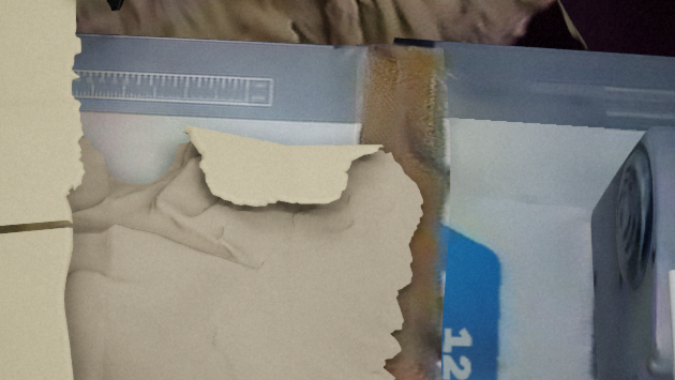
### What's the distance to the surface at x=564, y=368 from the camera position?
1.58 m.

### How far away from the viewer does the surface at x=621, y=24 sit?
2.55 m.

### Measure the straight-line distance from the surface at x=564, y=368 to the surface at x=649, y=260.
0.19 m.

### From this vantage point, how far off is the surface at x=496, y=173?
1.64 m.

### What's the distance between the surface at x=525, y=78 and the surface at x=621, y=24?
0.91 m.

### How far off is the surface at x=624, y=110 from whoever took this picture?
1.67 m.

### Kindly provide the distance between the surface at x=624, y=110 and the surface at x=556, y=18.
0.38 m.

